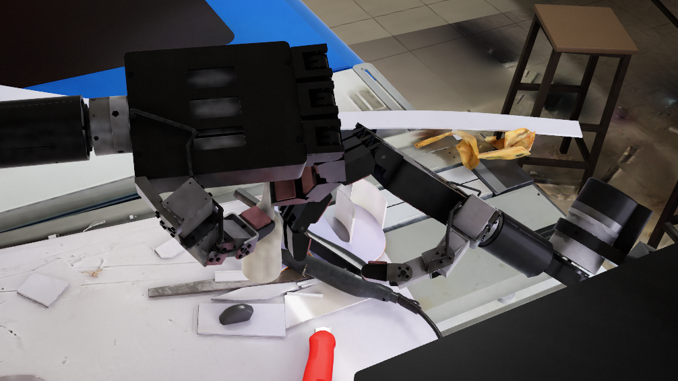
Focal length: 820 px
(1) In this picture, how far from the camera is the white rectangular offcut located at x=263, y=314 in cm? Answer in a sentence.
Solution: Judging by eye, the white rectangular offcut located at x=263, y=314 is 106 cm from the camera.
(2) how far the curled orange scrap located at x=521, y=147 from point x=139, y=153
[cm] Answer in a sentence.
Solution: Between the curled orange scrap located at x=521, y=147 and point x=139, y=153, the distance is 82 cm.
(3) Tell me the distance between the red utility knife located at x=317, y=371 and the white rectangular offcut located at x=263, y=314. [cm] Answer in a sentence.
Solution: The red utility knife located at x=317, y=371 and the white rectangular offcut located at x=263, y=314 sit about 12 cm from each other.
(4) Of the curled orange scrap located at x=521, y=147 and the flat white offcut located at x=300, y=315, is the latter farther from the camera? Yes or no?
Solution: no
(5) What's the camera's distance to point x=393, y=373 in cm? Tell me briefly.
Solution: The image puts point x=393, y=373 at a depth of 25 cm.
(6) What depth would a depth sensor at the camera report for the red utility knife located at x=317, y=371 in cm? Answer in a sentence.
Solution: Judging by eye, the red utility knife located at x=317, y=371 is 98 cm from the camera.
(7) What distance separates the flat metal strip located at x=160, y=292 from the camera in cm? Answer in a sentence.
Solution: Measured from the camera, the flat metal strip located at x=160, y=292 is 107 cm away.
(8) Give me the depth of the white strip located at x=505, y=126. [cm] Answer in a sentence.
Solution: The distance from the camera to the white strip located at x=505, y=126 is 136 cm.
